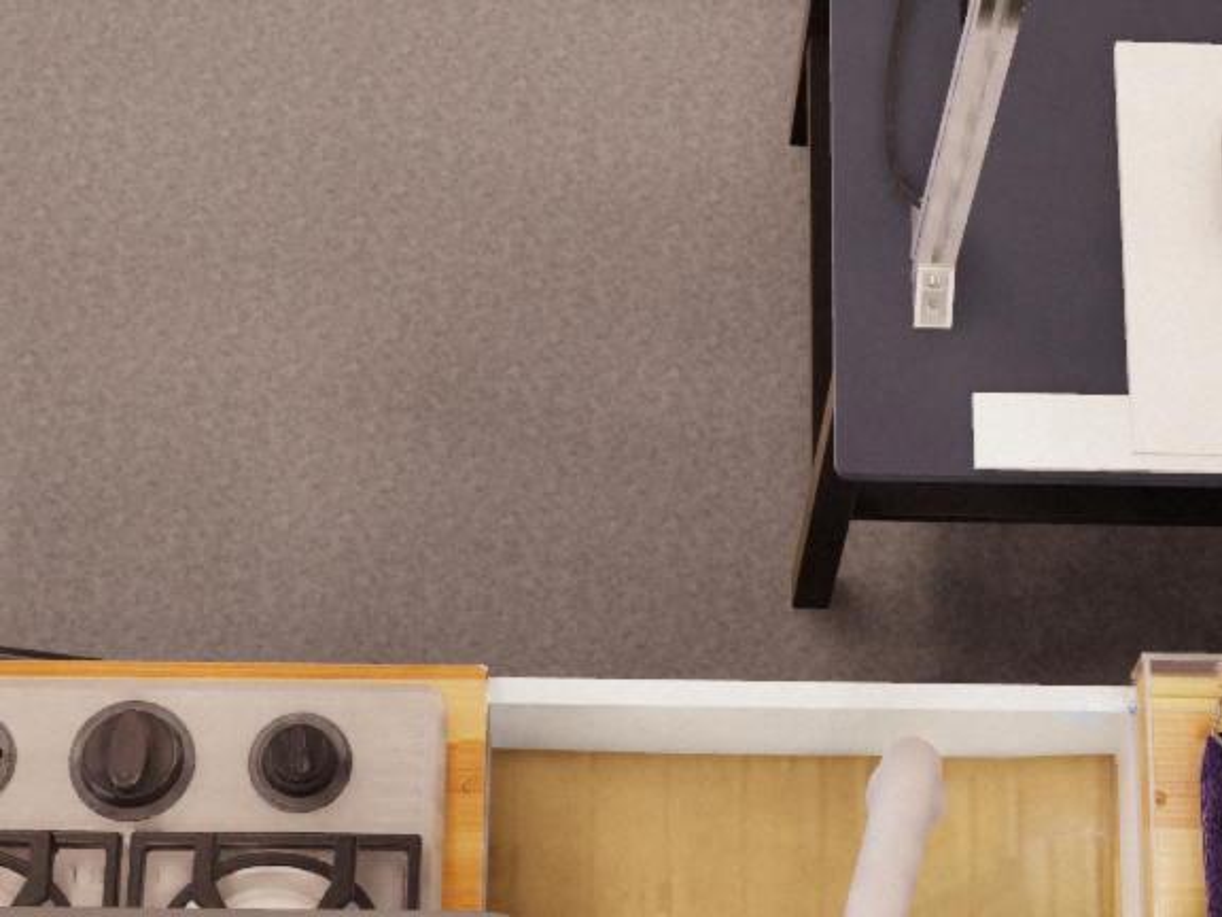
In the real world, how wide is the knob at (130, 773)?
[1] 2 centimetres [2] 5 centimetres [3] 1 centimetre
[2] 5 centimetres
